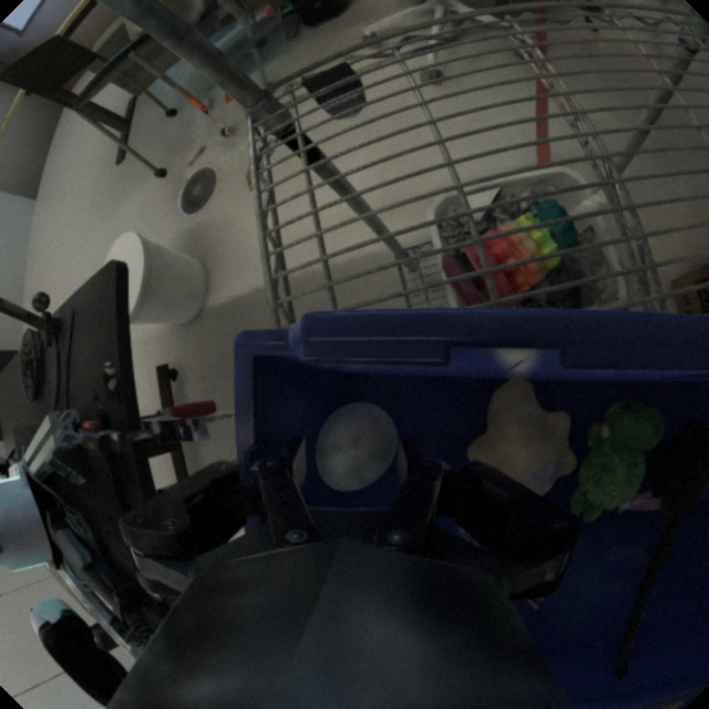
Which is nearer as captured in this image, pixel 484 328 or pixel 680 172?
pixel 484 328

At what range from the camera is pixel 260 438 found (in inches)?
6.40

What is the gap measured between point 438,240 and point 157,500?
2.113ft

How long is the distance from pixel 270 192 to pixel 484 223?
48.9cm

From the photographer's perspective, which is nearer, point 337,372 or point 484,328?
point 484,328

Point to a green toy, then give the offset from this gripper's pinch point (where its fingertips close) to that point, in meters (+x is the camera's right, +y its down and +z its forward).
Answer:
[605,479], offset (0.135, 0.013, -0.043)

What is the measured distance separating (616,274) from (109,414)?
1.440 feet

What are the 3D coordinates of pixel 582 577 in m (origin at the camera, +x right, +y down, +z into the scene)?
(0.117, 0.115, 0.116)

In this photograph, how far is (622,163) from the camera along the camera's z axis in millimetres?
391

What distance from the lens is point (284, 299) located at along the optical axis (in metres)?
0.24

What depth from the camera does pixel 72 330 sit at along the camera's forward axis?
31.0 cm

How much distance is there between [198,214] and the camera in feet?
4.03

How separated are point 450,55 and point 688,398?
1329 millimetres

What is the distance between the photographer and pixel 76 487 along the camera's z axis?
30.6 centimetres

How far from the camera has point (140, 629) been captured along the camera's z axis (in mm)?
212

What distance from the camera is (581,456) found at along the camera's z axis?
0.530ft

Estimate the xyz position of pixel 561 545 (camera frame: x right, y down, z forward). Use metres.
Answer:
(0.058, 0.054, 0.071)
